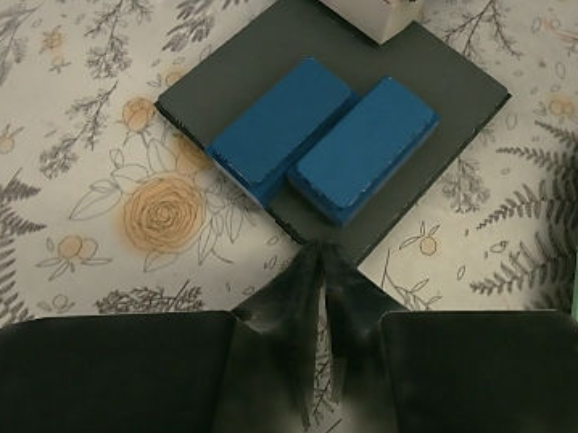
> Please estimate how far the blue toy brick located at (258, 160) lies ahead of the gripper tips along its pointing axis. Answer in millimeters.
23 millimetres
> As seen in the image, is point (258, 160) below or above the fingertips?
Above
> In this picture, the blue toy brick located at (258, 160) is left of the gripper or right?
Left
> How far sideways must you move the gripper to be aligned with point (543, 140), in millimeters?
Right by 116 millimetres
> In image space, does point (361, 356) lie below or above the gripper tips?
Below
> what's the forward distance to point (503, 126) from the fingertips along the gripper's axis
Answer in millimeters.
67 millimetres
